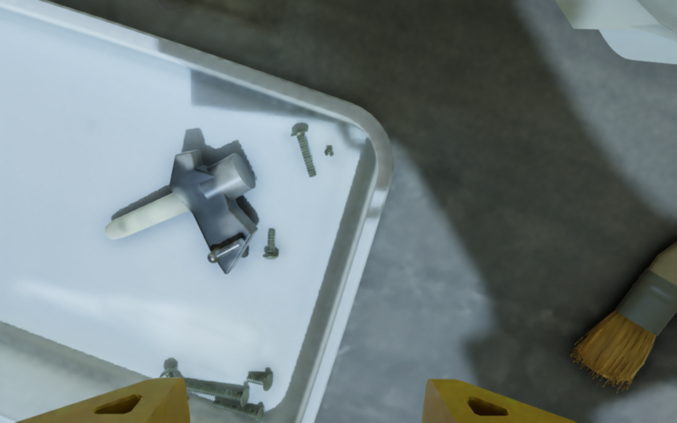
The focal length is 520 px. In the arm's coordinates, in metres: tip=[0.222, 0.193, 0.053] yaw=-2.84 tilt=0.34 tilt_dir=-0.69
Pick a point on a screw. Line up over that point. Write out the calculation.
Screw: at (231, 406)
Going straight down, the gripper lands at: (361, 260)
Offset right in the image ~ -0.062 m
Offset up in the image ~ -0.083 m
Image right, in the arm's axes = (cos(yaw), sin(yaw)) = (cos(-2.84), sin(-2.84)) = (-0.955, -0.297)
Image up, in the arm's axes = (-sin(yaw), cos(yaw)) = (0.297, -0.955)
Move = offset right * image right + offset up * image up = -0.062 * (-0.955, -0.297) + (-0.083) * (0.297, -0.955) = (0.035, 0.098) m
Target = tip + move = (0.222, 0.193) + (0.035, 0.098) = (0.257, 0.291) m
Distance to move = sqrt(0.035**2 + 0.098**2) = 0.104 m
Lined up already (within 0.02 m)? 0.104 >= 0.02, so no
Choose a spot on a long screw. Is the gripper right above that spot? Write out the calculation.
Long screw: at (299, 131)
Going straight down, the gripper lands at: (361, 260)
Offset right in the image ~ -0.030 m
Offset up in the image ~ 0.043 m
Image right, in the arm's axes = (cos(yaw), sin(yaw)) = (cos(-2.84), sin(-2.84)) = (-0.955, -0.297)
Image up, in the arm's axes = (-sin(yaw), cos(yaw)) = (0.297, -0.955)
Move = offset right * image right + offset up * image up = -0.030 * (-0.955, -0.297) + 0.043 * (0.297, -0.955) = (0.041, -0.032) m
Target = tip + move = (0.222, 0.193) + (0.041, -0.032) = (0.263, 0.161) m
Distance to move = sqrt(0.041**2 + (-0.032)**2) = 0.052 m
Lined up (within 0.02 m)? 0.052 >= 0.02, so no
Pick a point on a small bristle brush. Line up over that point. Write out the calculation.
Small bristle brush: at (637, 319)
Going straight down, the gripper lands at: (361, 260)
Offset right in the image ~ 0.103 m
Offset up in the image ~ -0.026 m
Image right, in the arm's axes = (cos(yaw), sin(yaw)) = (cos(-2.84), sin(-2.84)) = (-0.955, -0.297)
Image up, in the arm's axes = (-sin(yaw), cos(yaw)) = (0.297, -0.955)
Move = offset right * image right + offset up * image up = 0.103 * (-0.955, -0.297) + (-0.026) * (0.297, -0.955) = (-0.106, -0.006) m
Target = tip + move = (0.222, 0.193) + (-0.106, -0.006) = (0.116, 0.187) m
Distance to move = sqrt((-0.106)**2 + (-0.006)**2) = 0.106 m
Lined up already (within 0.02 m)? 0.106 >= 0.02, so no
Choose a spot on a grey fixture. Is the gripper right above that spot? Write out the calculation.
Grey fixture: at (223, 186)
Going straight down, the gripper lands at: (361, 260)
Offset right in the image ~ -0.058 m
Offset up in the image ~ 0.021 m
Image right, in the arm's axes = (cos(yaw), sin(yaw)) = (cos(-2.84), sin(-2.84)) = (-0.955, -0.297)
Image up, in the arm's axes = (-sin(yaw), cos(yaw)) = (0.297, -0.955)
Move = offset right * image right + offset up * image up = -0.058 * (-0.955, -0.297) + 0.021 * (0.297, -0.955) = (0.062, -0.003) m
Target = tip + move = (0.222, 0.193) + (0.062, -0.003) = (0.284, 0.190) m
Distance to move = sqrt(0.062**2 + (-0.003)**2) = 0.062 m
Lined up (within 0.02 m)? 0.062 >= 0.02, so no
